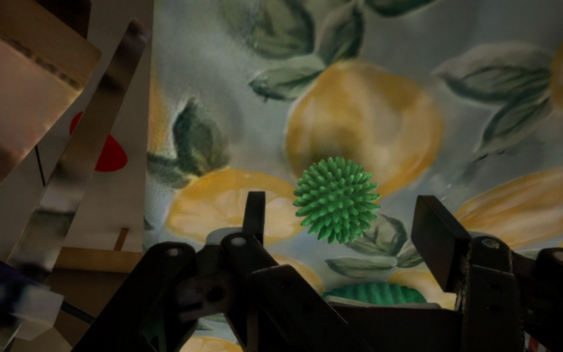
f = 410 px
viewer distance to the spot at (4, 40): 14.1cm
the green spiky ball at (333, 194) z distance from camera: 17.0cm
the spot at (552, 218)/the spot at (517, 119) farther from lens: The spot at (552, 218)
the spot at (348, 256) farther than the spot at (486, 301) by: 16.4cm
